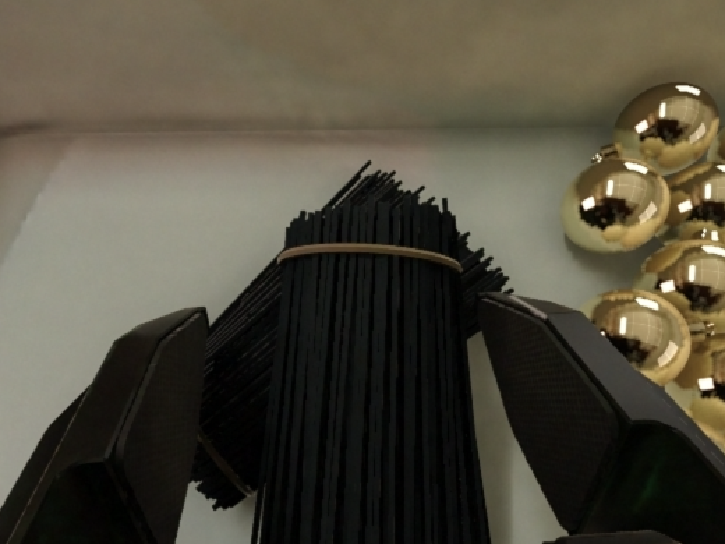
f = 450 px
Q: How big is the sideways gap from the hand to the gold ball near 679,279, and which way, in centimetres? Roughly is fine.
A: For the gold ball near 679,279: 10 cm to the right.
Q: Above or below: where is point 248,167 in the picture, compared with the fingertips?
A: Point 248,167 appears above the fingertips in the picture.
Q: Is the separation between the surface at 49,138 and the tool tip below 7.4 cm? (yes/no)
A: No
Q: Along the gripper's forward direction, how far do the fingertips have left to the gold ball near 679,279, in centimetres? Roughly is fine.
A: Close to 2 cm.
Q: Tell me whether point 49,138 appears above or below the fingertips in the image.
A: Point 49,138 appears above the fingertips in the image.
